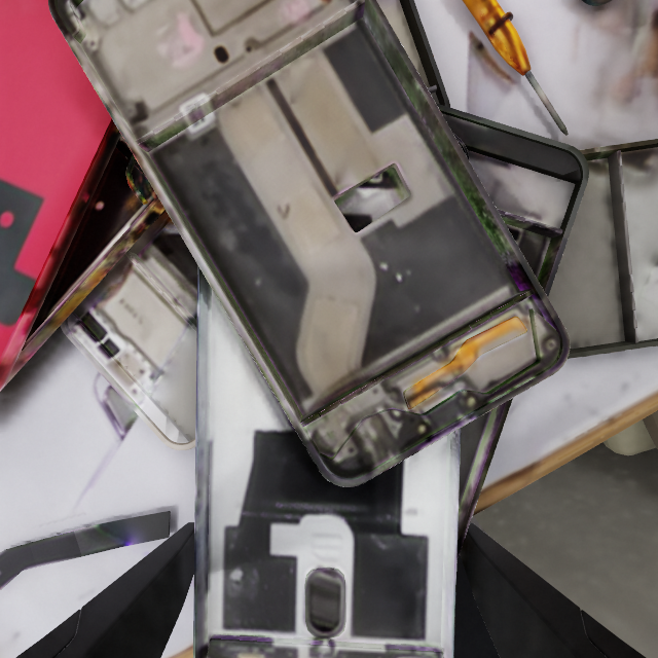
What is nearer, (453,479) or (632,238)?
(453,479)

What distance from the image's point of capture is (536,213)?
0.300 ft

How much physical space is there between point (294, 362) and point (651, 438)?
1234 mm

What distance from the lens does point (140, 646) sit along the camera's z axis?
71mm

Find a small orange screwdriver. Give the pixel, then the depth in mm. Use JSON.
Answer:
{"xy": [506, 35], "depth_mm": 106}

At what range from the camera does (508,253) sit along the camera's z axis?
3.15 inches

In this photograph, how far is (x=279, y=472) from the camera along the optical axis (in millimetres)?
92

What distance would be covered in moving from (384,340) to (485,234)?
0.041 metres

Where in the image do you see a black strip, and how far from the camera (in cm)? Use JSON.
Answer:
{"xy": [156, 529], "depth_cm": 11.4}

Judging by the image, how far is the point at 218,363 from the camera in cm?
9.2

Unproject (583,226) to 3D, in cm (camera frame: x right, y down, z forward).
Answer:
(9.5, -3.8, 11.2)

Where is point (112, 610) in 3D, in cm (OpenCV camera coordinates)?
(-4.8, 6.2, 6.6)

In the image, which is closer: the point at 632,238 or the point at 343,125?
the point at 343,125

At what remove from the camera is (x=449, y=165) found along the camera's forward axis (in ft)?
0.271

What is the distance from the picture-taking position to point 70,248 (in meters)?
0.103

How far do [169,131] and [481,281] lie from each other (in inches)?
3.80

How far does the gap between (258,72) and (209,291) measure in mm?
62

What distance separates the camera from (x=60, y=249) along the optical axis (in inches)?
3.65
